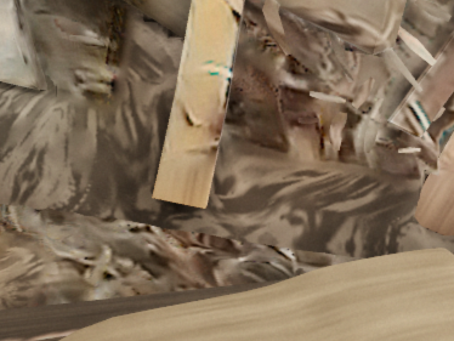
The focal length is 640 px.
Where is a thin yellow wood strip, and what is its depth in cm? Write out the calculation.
Position in the image: (192, 149)
Edges: (177, 79), (230, 90)
Apparent size = √((230 - 177)² + (90 - 79)²) = 54 px
Actual size ≈ 1.9 cm
Depth = focal length · actual size / apparent size = 640 · 1.9 / 54 = 22.5 cm
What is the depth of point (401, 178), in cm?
22.8
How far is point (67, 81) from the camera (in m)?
0.248
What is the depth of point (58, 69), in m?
0.249
